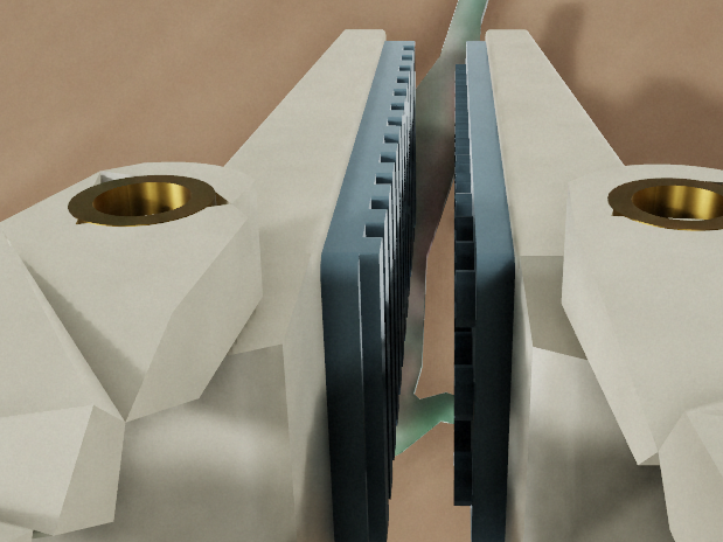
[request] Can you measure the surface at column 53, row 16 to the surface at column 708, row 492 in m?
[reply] 0.123 m
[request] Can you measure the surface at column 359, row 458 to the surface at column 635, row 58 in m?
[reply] 0.083 m
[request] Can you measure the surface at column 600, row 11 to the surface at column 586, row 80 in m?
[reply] 0.009 m
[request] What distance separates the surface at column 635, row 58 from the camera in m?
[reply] 0.122 m
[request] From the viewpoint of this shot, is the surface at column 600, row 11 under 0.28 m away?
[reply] Yep
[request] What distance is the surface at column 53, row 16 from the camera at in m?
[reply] 0.131 m
